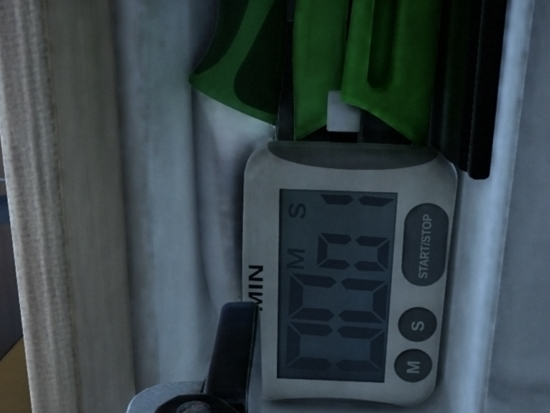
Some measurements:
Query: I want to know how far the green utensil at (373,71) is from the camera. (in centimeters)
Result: 22.8
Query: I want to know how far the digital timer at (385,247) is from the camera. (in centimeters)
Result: 23.7
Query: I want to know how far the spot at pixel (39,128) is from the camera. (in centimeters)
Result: 16.8
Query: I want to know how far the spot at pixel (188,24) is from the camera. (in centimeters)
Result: 23.4
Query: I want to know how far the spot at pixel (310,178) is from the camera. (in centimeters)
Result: 23.1
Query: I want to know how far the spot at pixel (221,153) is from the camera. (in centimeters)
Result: 24.5
